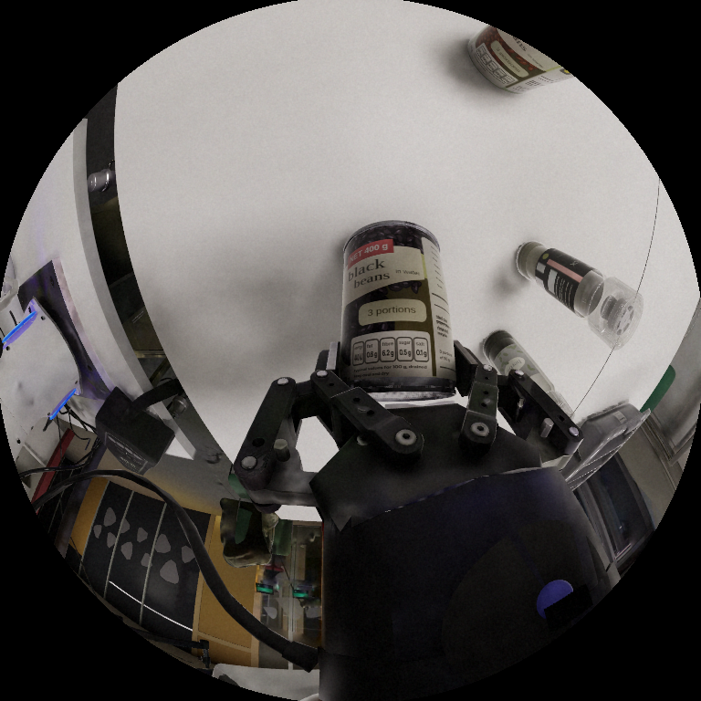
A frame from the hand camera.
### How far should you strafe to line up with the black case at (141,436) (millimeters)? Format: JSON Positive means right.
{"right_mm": -351}

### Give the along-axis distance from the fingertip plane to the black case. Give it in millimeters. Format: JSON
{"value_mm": 23}

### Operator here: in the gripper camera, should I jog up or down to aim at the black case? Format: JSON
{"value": "down"}

